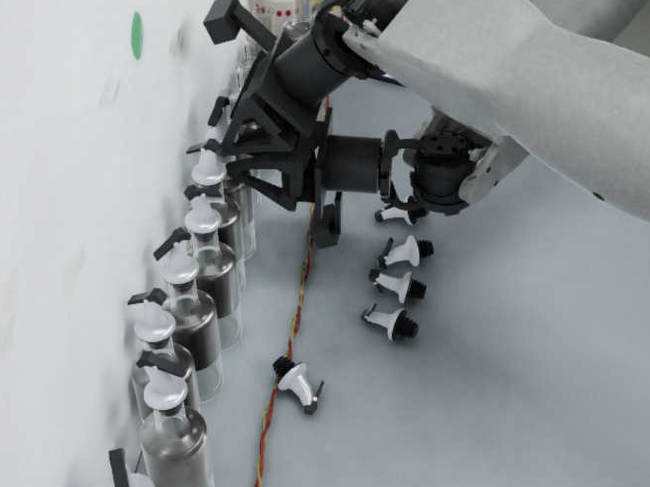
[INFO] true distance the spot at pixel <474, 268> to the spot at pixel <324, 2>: 36.2 cm
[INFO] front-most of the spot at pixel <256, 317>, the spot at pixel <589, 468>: the spot at pixel <589, 468>
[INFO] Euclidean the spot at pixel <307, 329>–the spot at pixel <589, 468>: 30.5 cm
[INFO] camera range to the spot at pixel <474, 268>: 105.6 cm
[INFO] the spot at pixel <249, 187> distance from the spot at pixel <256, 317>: 13.6 cm
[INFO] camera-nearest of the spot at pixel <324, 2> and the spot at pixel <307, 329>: the spot at pixel <324, 2>
